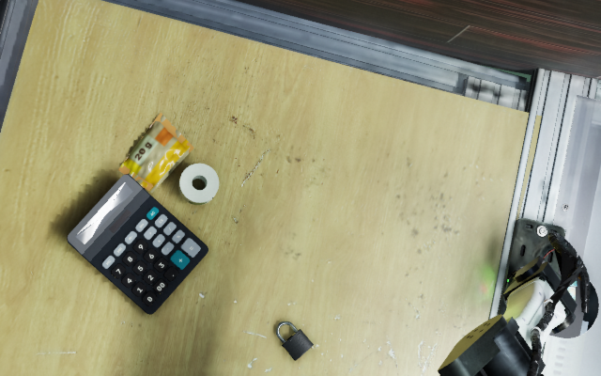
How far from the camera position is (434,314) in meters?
1.78

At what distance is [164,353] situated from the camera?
171.7 cm

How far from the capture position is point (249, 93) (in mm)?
1779

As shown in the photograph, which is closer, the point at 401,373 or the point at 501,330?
the point at 501,330

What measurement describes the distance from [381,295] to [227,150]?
28.6 centimetres

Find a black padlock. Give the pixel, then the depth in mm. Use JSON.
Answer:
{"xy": [299, 349], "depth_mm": 1731}

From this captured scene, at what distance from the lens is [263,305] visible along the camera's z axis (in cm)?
174.4

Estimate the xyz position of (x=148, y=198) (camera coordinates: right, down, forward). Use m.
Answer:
(-0.200, 0.014, 1.724)

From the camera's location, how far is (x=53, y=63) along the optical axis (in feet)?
5.72

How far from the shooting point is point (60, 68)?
1.74 m

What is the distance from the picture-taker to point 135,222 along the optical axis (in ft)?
5.64

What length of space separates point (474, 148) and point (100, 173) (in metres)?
0.52

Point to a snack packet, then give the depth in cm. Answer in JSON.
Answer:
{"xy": [164, 144], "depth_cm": 173.7}

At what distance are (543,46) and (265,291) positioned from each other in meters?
0.49

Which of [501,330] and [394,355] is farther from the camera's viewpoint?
[394,355]

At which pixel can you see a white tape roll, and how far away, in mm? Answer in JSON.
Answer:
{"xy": [207, 195], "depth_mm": 1722}

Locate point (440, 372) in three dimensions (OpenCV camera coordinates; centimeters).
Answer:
(14.7, 19.4, 137.0)

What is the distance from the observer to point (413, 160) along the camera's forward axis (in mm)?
1802

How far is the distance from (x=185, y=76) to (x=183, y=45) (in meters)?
0.04

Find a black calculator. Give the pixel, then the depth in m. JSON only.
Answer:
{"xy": [128, 219], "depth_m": 1.716}

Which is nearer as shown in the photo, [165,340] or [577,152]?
[165,340]
